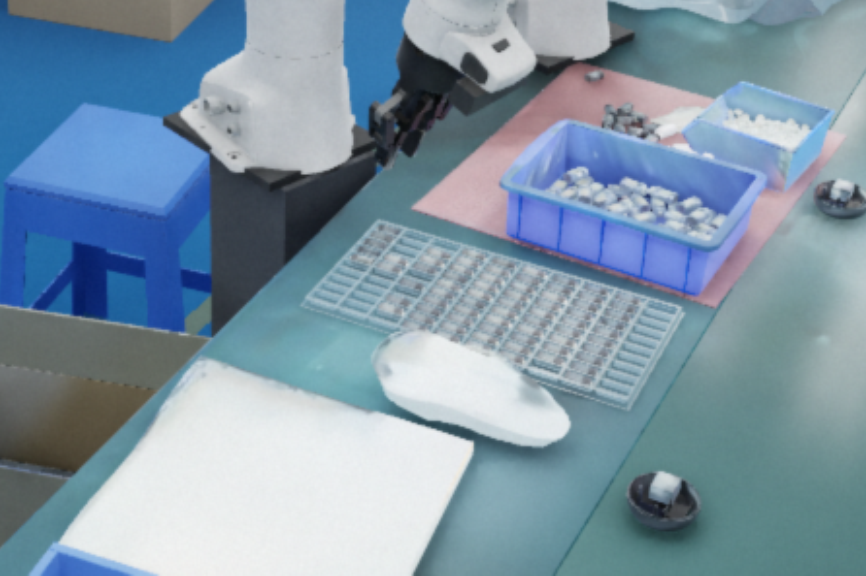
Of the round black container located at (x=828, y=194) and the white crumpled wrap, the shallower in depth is the white crumpled wrap.
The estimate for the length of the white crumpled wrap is 18 cm.
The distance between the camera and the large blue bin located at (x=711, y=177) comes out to 178 cm.
